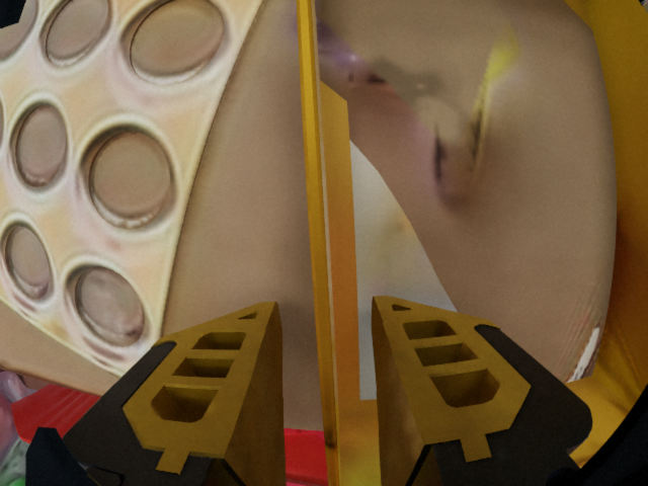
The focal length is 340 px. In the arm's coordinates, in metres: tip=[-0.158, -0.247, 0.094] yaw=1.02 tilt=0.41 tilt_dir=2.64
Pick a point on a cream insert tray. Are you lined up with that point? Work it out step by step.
Cream insert tray: at (95, 79)
Going straight down, the gripper lands at: (326, 296)
Offset right in the picture ≈ -0.083 m
Offset up in the picture ≈ 0.086 m
Picture right, in the arm's axes = (cos(yaw), sin(yaw)) = (cos(1.02), sin(1.02)) = (0.523, 0.852)
Picture up, in the arm's axes = (-sin(yaw), cos(yaw)) = (-0.852, 0.523)
Move = offset right × picture right + offset up × picture up = -0.083 × (0.523, 0.852) + 0.086 × (-0.852, 0.523) = (-0.117, -0.026) m
Goal = tip + move = (-0.158, -0.247) + (-0.117, -0.026) = (-0.275, -0.273) m
Length of the move = √((-0.117)² + (-0.026)²) = 0.120 m
Lined up (within 0.02 m)? 0.120 ≥ 0.02, so no
